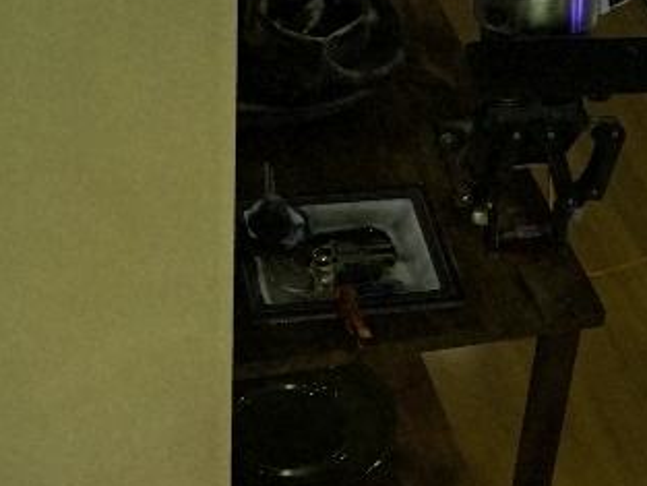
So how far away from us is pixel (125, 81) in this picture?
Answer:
72.0 centimetres
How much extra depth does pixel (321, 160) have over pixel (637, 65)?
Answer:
27.2 centimetres
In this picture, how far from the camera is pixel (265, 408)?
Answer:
170.3 centimetres
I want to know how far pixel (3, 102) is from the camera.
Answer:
71.3 centimetres
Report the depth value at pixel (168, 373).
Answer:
82.7 centimetres
